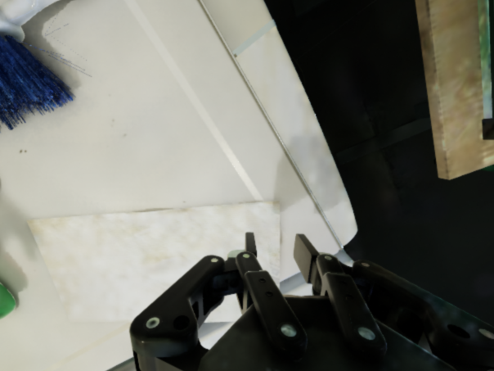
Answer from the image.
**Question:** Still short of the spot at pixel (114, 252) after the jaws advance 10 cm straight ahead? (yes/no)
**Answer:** no

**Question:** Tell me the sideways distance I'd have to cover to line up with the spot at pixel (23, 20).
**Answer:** 19.5 cm left

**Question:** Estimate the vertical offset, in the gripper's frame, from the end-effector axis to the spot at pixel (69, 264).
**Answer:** 6.0 cm down

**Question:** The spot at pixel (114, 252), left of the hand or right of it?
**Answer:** left

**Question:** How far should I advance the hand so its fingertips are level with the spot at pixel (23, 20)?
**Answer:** 4.1 cm

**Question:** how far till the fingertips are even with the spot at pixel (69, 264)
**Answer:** 5.9 cm

